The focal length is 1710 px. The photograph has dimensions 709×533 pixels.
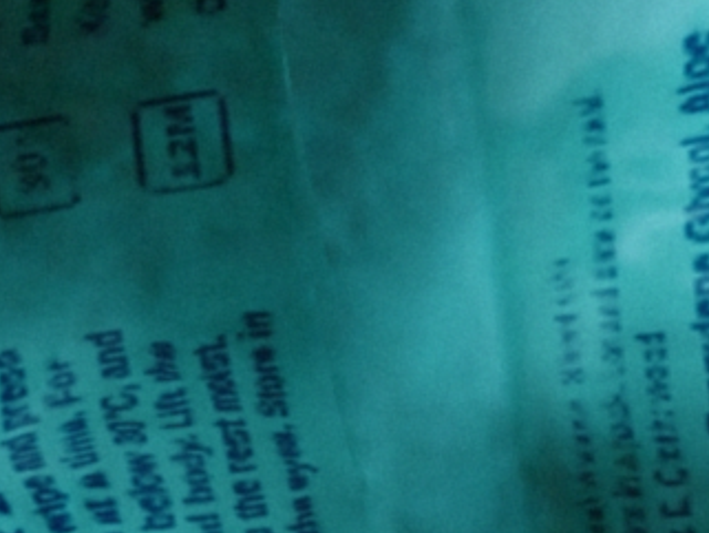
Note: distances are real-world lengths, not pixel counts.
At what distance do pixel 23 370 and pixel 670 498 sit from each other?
31mm

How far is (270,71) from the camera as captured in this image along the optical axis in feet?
0.25

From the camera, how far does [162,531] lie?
8.6cm

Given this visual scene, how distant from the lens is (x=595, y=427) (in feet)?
0.26

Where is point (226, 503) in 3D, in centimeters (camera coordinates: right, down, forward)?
(-0.6, 1.2, 8.5)

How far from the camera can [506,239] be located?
76mm

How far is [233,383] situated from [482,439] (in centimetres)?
1.2

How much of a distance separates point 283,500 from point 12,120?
2.3 cm

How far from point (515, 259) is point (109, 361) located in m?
0.02

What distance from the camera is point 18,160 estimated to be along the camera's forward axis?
0.08m

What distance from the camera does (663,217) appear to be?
0.07 metres

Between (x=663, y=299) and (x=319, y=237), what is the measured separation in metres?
0.02

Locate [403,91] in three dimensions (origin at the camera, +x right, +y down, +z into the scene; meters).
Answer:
(0.002, -0.007, 0.074)

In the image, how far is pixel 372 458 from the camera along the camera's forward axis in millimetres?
81

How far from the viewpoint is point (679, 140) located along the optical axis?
7.4cm

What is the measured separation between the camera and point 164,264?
0.08 meters

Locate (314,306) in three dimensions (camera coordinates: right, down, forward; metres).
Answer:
(-0.002, 0.002, 0.080)
